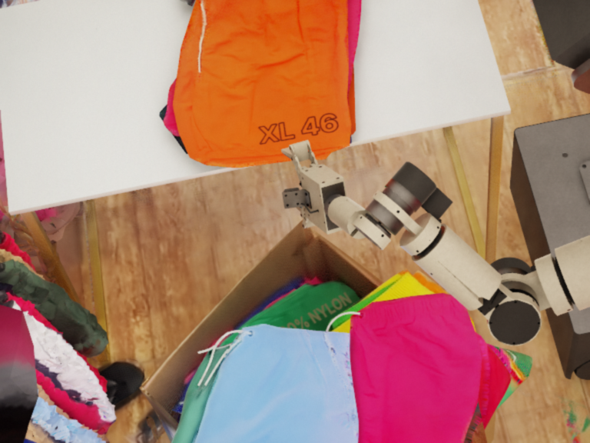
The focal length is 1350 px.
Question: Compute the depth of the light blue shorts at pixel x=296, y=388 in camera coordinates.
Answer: 8 ft

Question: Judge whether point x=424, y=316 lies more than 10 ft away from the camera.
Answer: no

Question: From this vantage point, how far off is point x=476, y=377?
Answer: 8 ft

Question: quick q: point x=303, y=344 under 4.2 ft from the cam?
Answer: no

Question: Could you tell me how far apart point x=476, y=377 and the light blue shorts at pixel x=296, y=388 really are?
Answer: 1 ft

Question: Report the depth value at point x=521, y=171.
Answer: 10 ft

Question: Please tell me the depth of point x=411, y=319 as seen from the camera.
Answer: 8 ft

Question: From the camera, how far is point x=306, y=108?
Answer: 8 ft

